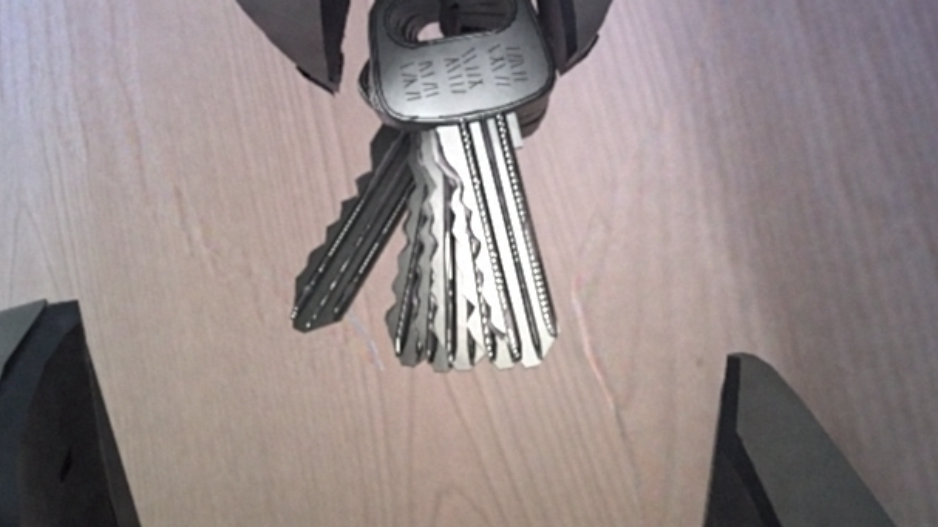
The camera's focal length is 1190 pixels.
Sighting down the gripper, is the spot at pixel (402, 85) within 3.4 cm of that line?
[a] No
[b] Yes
b
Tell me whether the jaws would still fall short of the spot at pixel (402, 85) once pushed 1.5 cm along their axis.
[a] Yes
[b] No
a
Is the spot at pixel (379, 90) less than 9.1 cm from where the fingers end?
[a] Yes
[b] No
a
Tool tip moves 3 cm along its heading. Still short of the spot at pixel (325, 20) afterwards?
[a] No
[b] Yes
a
